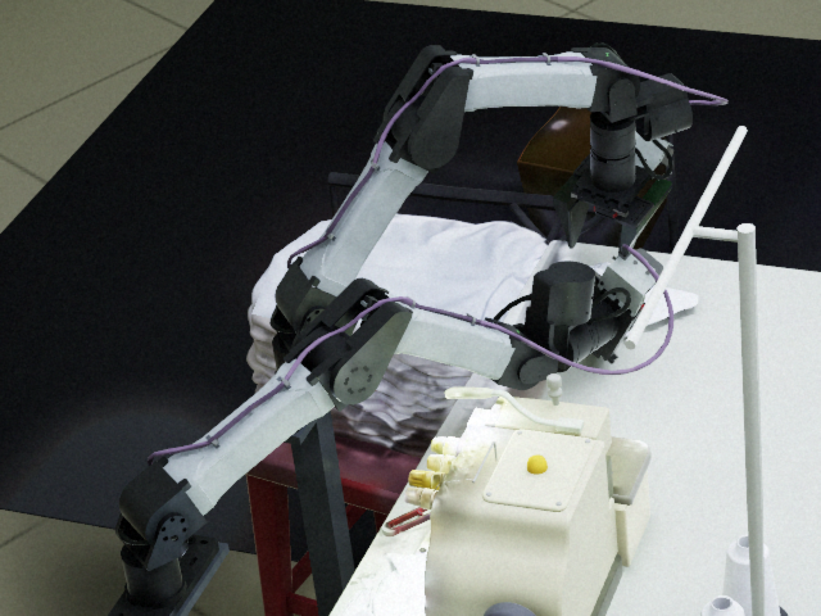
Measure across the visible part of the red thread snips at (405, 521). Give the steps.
Real span ≈ 5.5 cm
Opposite edges: (382, 533), (423, 513)
Span in pixels = √((423 - 382)² + (533 - 513)²) = 46 px
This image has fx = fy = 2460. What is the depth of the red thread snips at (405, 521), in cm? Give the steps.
Distance = focal length · real span / span in pixels = 2460 · 5.5 / 46 = 294.1 cm
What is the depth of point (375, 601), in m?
2.747
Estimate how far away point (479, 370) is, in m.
2.880
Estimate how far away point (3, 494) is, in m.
4.213
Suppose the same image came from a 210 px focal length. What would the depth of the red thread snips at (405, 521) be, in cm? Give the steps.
Distance = focal length · real span / span in pixels = 210 · 5.5 / 46 = 25.1 cm
